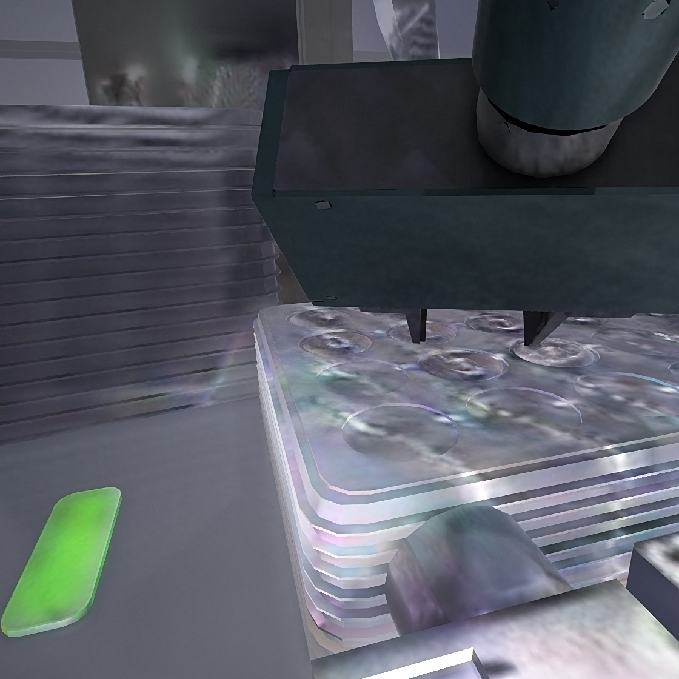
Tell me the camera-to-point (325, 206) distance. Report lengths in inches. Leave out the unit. 5.2
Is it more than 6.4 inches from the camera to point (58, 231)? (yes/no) Yes.
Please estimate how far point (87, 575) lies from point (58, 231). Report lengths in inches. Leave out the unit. 9.2
